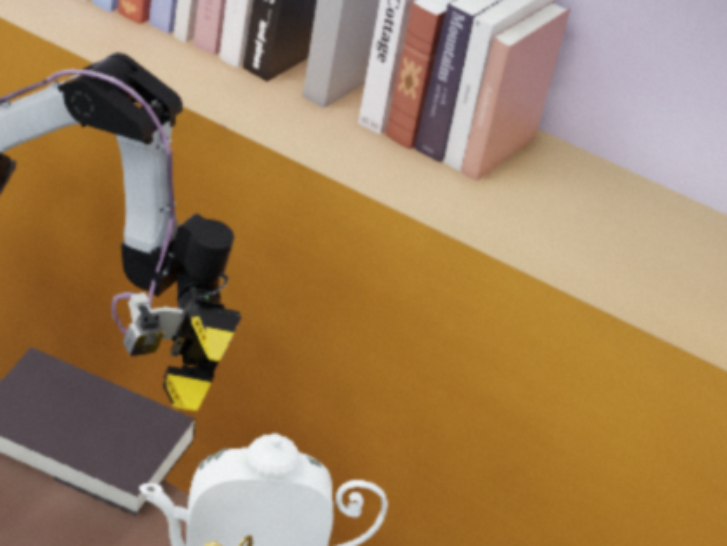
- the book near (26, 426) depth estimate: 2.30m
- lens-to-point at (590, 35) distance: 2.58m
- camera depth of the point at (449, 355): 2.59m
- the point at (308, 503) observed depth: 2.02m
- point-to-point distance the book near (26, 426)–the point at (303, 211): 0.52m
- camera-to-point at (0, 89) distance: 2.79m
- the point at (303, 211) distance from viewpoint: 2.60m
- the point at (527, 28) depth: 2.49m
